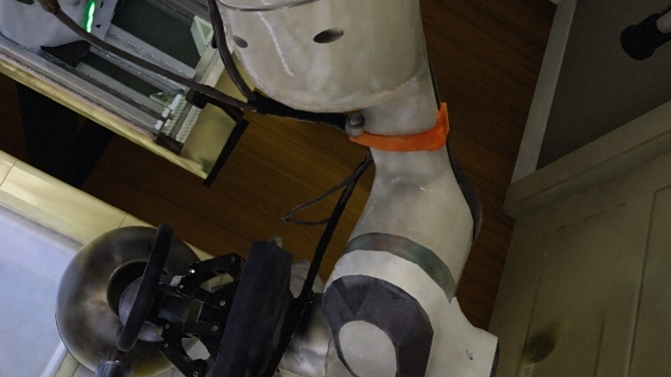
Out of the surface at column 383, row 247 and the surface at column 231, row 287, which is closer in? the surface at column 383, row 247
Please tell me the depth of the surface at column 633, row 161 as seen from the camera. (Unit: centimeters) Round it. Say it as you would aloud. one hundred eighty-five centimetres
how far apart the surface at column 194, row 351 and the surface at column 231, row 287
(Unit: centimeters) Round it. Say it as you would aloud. twenty-six centimetres
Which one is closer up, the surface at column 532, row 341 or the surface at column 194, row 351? the surface at column 194, row 351
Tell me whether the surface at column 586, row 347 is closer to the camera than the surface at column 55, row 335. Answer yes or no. no
